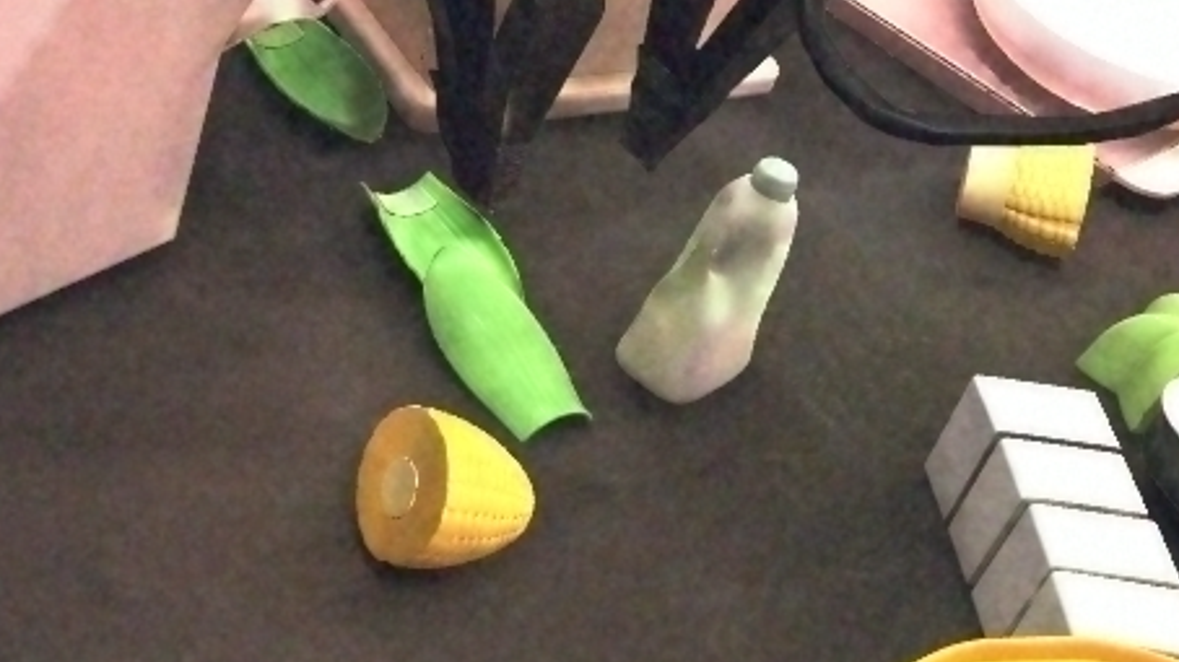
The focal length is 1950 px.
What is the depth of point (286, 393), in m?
0.51
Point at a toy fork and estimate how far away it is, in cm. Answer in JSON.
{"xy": [268, 11], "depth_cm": 51.4}
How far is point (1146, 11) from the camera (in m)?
0.78
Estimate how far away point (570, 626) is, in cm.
47.3
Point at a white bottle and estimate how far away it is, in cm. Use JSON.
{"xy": [736, 255], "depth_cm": 52.6}
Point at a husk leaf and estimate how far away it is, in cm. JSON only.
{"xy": [486, 341], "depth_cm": 52.8}
